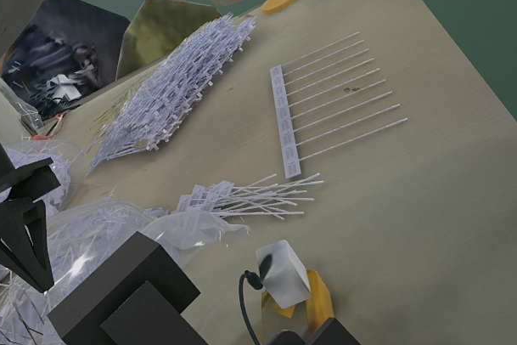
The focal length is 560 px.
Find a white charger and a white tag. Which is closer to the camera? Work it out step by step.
White charger: at (282, 278), depth ≈ 47.9 cm
White tag: at (291, 167), depth ≈ 72.5 cm
Compare the depths: 47.9 < 72.5
Closer: white charger
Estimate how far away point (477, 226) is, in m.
0.515
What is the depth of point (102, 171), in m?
1.075
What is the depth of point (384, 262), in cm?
53.9
